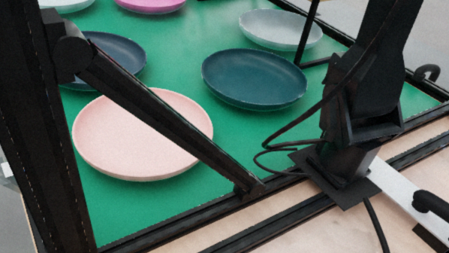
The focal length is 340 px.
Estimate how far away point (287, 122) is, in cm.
57.5
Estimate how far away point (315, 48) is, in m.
0.795
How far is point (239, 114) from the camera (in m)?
0.578
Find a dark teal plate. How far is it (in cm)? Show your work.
Location: (254, 77)
Edge pixels: (201, 69), (306, 90)
Span in the image = sqrt((306 - 201)^2 + (90 - 69)^2) = 107 px
True span ≈ 19.8 cm
Depth = focal length * true span / span in the image = 340 * 19.8 / 107 = 62.9 cm
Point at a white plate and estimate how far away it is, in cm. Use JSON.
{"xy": [267, 31], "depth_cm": 82.5}
